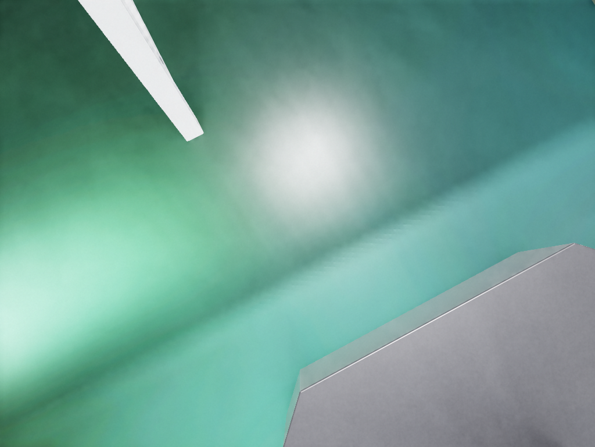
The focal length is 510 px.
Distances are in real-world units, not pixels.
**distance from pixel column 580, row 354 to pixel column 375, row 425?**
32.7 cm

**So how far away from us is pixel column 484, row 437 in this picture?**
75.9 cm

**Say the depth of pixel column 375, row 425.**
76.3 cm

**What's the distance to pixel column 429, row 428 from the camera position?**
76.2 cm

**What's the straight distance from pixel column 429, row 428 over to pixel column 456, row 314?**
17.4 cm

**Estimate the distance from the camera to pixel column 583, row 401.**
76.5 cm

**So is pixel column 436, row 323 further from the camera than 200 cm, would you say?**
no

